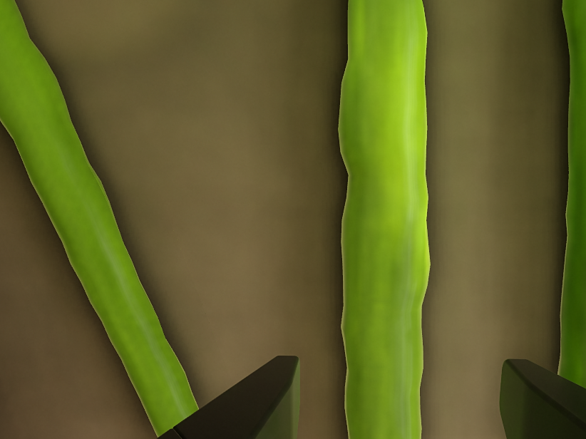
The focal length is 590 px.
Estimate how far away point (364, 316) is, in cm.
14.1
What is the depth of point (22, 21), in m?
0.143
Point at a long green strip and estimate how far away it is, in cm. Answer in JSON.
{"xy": [383, 75], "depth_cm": 13.3}
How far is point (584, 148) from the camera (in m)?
0.140
